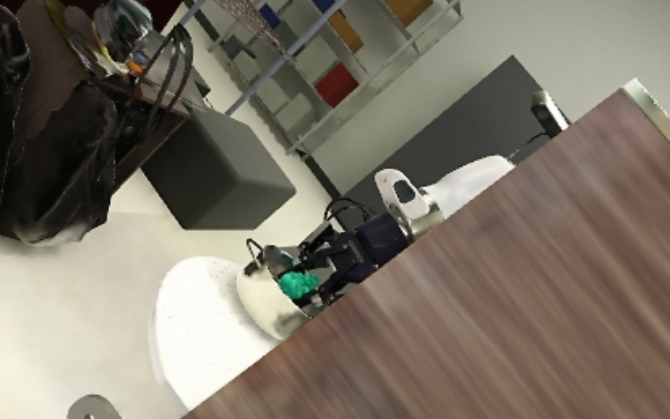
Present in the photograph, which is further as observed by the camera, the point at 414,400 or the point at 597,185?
the point at 414,400

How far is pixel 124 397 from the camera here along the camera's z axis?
1.133 metres

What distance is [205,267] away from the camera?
0.646 meters

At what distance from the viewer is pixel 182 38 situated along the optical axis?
115.8 cm

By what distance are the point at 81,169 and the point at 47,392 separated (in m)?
0.476

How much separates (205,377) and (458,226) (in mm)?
286

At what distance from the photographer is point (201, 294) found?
1.943 ft

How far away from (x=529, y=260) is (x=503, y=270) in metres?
0.018

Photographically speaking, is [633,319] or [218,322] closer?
[633,319]

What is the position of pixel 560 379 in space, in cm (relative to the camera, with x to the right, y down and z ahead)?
(15.6, 12.0, 36.3)

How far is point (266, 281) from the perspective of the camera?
25.23 inches

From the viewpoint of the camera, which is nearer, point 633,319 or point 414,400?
point 633,319

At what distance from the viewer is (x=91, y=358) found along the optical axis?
1.136 meters

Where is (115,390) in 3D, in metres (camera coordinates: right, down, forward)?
(-0.517, 0.425, 1.127)

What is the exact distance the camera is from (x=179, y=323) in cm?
51.3

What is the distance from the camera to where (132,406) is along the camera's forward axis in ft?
3.715

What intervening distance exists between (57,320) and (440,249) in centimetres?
106.7
